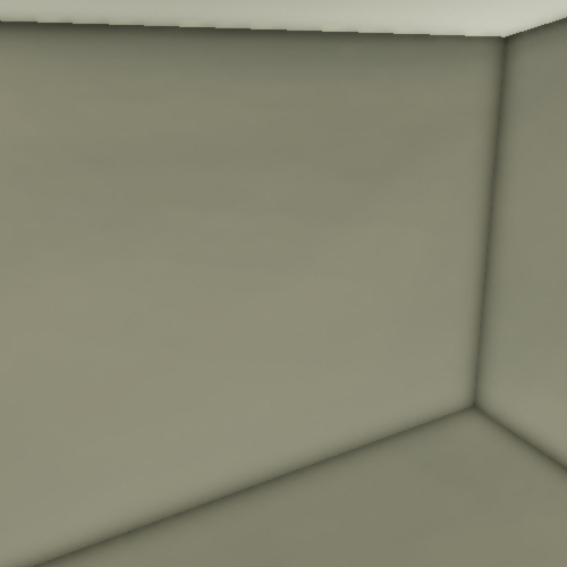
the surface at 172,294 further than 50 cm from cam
No
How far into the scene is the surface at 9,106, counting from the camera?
18.0 cm
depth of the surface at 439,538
25.7 cm
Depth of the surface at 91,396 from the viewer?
23.4 cm
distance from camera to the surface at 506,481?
29.5 cm
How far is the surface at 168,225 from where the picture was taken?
22.4 cm
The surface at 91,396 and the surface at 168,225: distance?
11.1 cm
